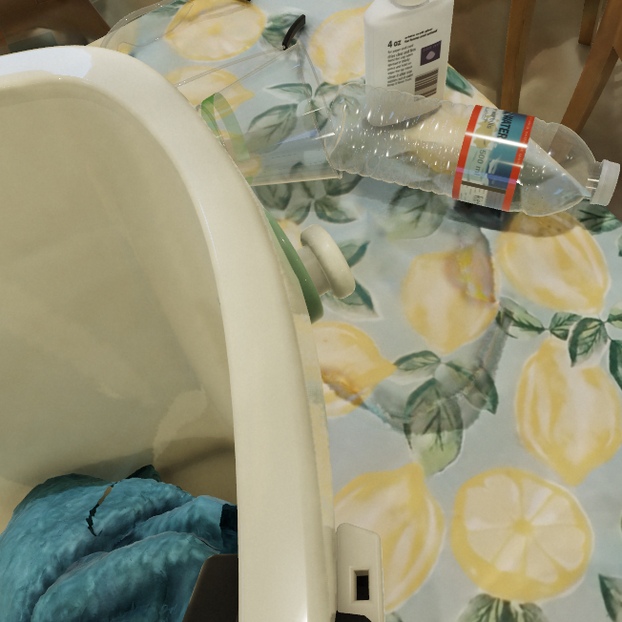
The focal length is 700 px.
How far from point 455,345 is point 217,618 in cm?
39.1

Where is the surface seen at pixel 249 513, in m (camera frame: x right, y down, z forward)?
(-0.006, 0.021, 0.072)

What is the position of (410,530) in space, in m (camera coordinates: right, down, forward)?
(0.058, 0.128, 0.400)

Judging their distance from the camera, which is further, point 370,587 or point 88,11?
point 88,11

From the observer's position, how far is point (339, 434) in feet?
1.41

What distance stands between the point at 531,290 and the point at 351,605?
0.42 meters

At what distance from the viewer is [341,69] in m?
0.57

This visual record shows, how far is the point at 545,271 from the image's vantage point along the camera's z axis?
467 millimetres

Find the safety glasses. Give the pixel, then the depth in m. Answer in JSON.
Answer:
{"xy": [138, 34], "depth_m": 0.591}

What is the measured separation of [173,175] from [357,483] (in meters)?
0.32

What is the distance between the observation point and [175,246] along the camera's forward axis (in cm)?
16.4

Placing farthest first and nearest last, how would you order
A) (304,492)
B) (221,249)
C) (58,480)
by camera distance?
(58,480) > (221,249) > (304,492)

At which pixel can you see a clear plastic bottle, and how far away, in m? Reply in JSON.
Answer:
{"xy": [537, 173], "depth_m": 0.441}

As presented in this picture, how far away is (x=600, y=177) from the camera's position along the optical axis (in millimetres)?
445

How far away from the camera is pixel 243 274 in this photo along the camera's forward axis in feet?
0.30

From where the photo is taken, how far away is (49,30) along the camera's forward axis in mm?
1060

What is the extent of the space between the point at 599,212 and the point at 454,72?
16.6 cm

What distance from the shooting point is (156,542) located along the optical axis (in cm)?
21.2

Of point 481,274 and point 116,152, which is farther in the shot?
point 481,274
